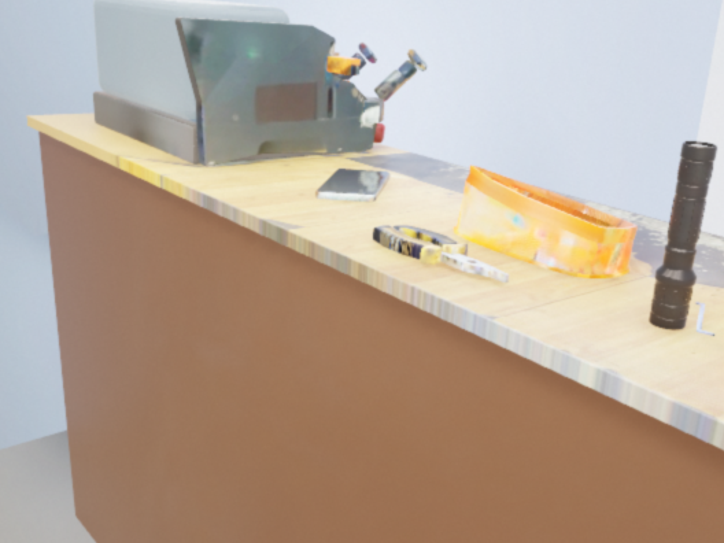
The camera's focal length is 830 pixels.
The grey machine @ (251, 73) sits 1.191m from the camera.
Between the surface at (202, 18) and the black flashlight @ (683, 244), the greater distance from the camera belongs to the surface at (202, 18).
A string stretched from the surface at (162, 81) to the black phone @ (369, 191) would measure 0.389m.
